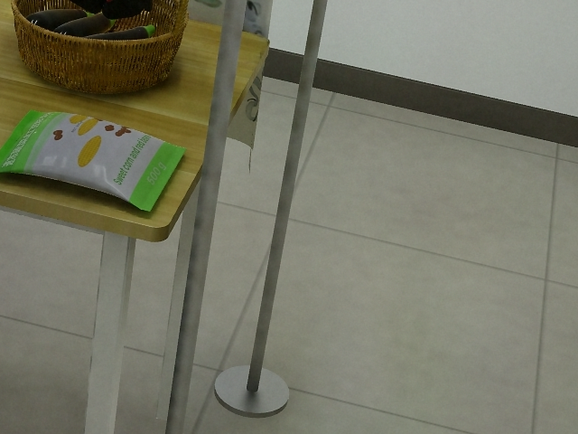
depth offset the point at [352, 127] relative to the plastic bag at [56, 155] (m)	1.90
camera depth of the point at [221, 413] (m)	2.64
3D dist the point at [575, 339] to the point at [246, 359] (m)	0.72
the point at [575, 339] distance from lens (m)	3.02
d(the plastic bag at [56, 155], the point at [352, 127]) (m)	1.95
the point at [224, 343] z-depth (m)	2.82
